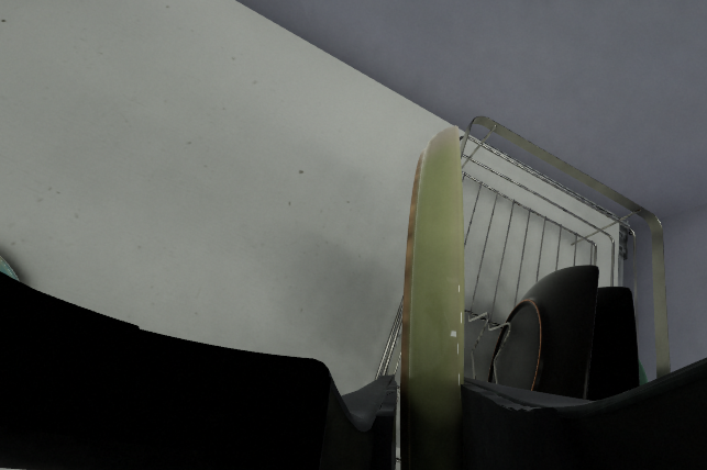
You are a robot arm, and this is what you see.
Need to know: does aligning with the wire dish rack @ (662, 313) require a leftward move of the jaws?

No.

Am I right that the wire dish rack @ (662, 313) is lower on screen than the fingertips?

No.

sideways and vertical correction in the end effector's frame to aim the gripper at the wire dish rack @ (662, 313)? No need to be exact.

Shift 0.32 m right and 0.15 m down.

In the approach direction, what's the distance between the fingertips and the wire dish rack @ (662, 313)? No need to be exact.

Around 0.24 m to go.

